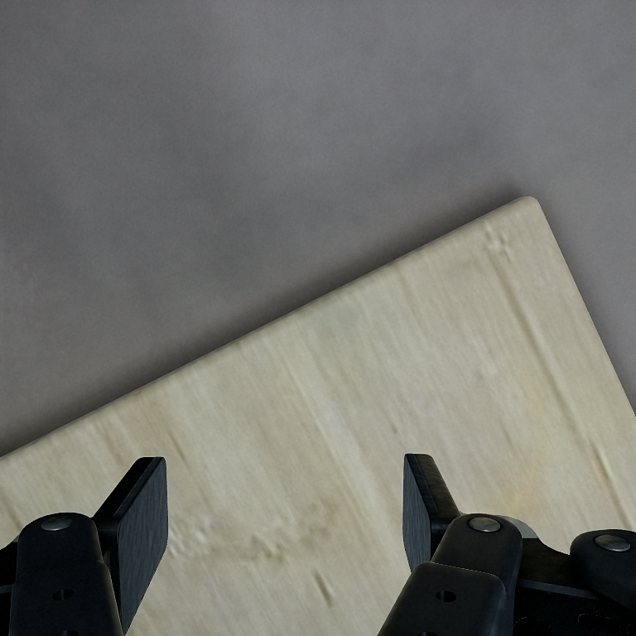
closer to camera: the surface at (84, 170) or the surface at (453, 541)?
the surface at (453, 541)
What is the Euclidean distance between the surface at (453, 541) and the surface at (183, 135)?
about 18.5 cm
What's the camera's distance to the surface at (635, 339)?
about 25.2 cm
